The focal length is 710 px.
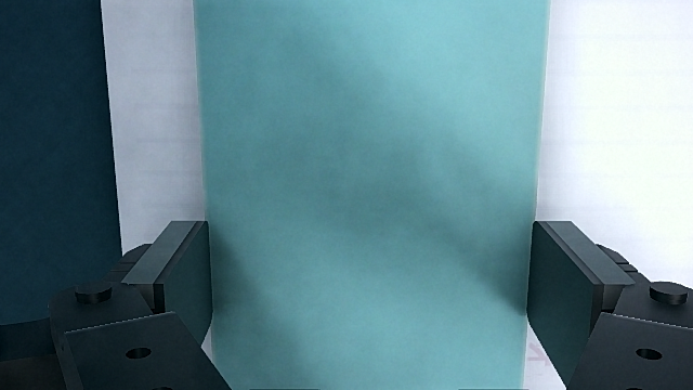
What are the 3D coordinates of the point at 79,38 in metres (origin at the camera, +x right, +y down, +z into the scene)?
(-0.063, -0.037, 0.167)

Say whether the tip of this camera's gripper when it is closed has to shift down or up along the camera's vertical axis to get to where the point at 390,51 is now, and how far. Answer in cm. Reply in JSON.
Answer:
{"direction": "up", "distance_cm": 4.2}

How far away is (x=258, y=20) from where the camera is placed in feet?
0.433

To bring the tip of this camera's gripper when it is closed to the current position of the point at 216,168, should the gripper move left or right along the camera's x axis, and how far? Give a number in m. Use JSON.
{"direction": "left", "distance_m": 0.030}

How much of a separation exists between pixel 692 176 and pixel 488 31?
0.070 meters

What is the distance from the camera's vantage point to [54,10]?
165mm

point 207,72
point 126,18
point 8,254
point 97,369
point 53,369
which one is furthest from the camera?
point 8,254

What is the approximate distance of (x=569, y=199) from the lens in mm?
168

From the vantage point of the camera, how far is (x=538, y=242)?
0.137 meters

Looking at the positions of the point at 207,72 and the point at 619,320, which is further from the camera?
the point at 207,72

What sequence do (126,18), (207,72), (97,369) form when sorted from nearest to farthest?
(97,369) → (207,72) → (126,18)

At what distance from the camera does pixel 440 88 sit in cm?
13.5

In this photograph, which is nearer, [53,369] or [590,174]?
[53,369]

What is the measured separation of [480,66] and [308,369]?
0.235 ft

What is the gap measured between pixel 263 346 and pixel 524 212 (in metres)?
0.060

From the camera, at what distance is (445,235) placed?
0.468ft

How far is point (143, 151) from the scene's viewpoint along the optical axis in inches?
6.54

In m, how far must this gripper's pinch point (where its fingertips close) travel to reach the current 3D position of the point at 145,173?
0.060

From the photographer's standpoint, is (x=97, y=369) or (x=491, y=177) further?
(x=491, y=177)

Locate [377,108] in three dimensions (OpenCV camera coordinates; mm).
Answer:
(6, -16, 136)

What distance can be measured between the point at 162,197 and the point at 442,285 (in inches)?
2.75

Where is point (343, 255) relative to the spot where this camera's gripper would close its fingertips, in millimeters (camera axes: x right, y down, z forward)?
(-5, -3, -1)

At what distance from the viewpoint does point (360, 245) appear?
143 millimetres

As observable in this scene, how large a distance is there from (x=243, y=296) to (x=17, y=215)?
0.070m

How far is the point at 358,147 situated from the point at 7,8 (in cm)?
9.2

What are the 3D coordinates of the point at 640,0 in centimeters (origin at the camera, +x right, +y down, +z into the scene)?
(6.4, -4.3, 15.6)

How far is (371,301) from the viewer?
0.480 feet
